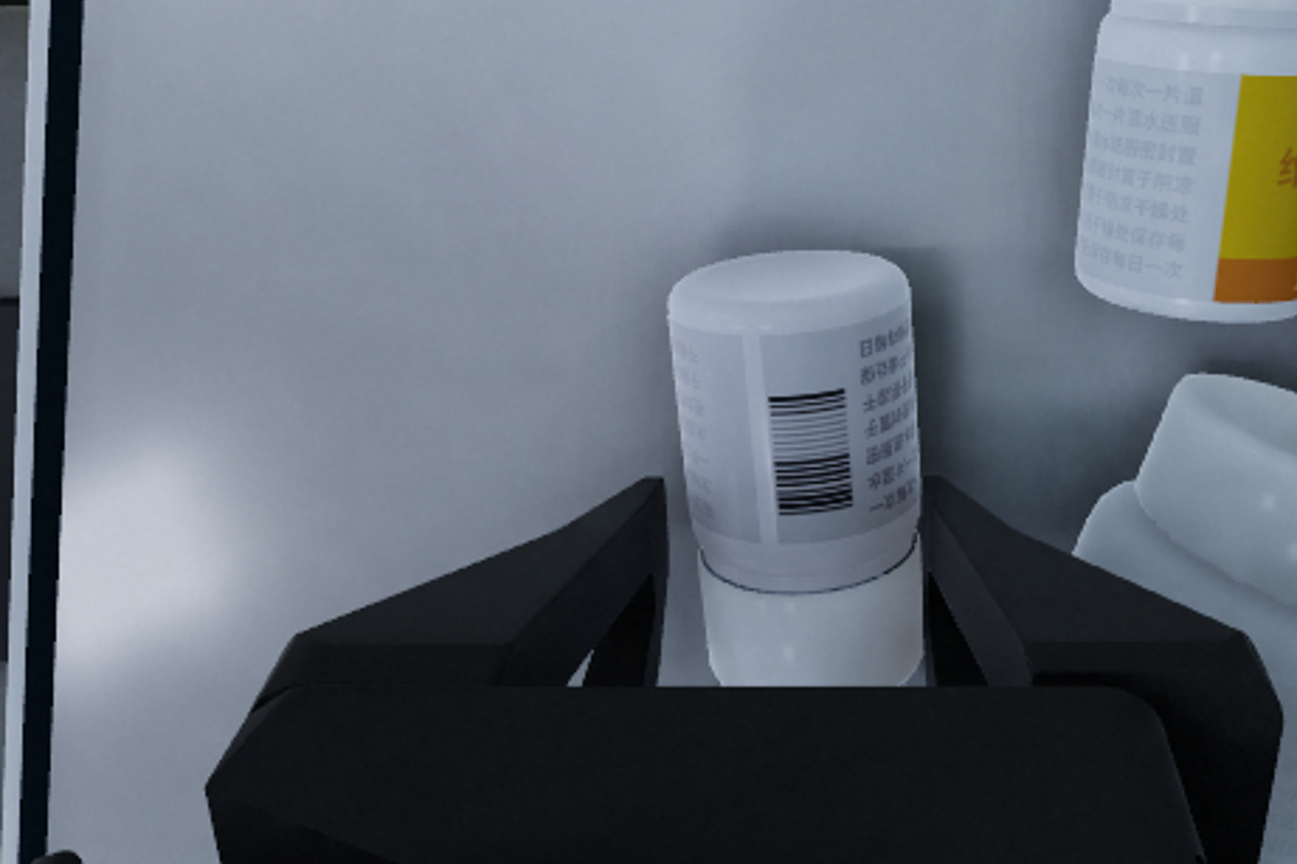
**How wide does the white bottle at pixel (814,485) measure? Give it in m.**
About 0.029 metres.

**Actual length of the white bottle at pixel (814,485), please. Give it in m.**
0.044 metres, roughly.

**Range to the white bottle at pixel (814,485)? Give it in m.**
0.160 metres or so.

